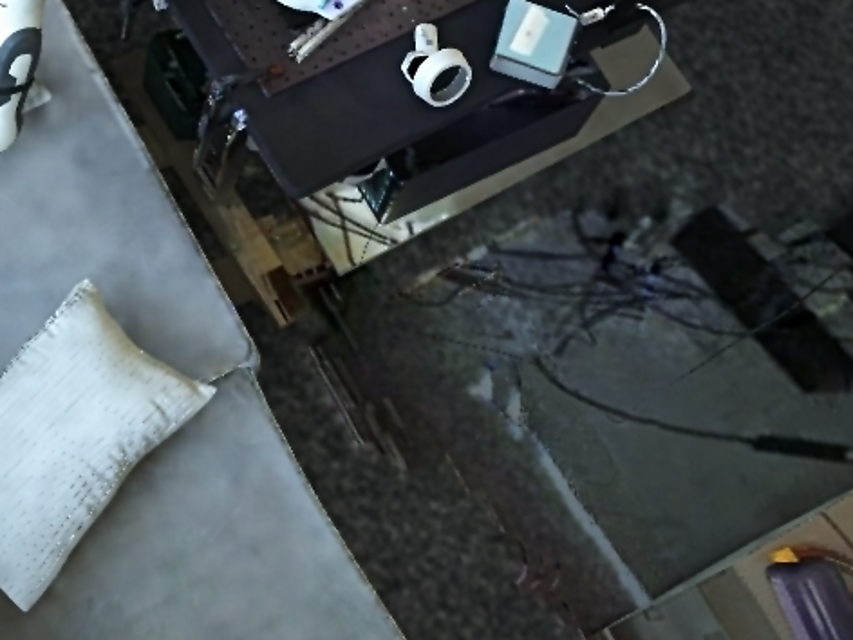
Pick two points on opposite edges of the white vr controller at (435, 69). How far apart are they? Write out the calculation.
Real span ≈ 9.6 cm
Edges: (415, 49), (460, 94)
Span in pixels = sqrt((460 - 415)^2 + (94 - 49)^2) = 64 px
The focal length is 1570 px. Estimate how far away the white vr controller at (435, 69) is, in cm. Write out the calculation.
Distance from the camera = focal length * real span / span in pixels = 1570 * 9.6 / 64 = 235.5 cm
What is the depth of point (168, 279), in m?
2.551
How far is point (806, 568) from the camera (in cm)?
229.4
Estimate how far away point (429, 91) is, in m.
2.351
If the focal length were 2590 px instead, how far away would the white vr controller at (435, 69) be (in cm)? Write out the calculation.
Distance from the camera = focal length * real span / span in pixels = 2590 * 9.6 / 64 = 388.5 cm
